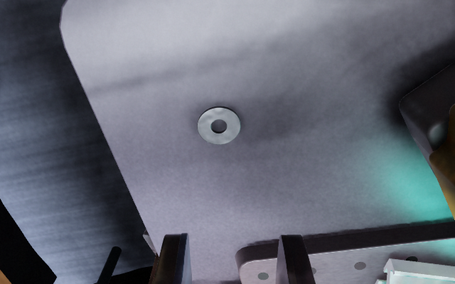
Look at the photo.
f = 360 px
The distance between the lens and the washer is 158 mm.
The washer is roughly 20 mm across.
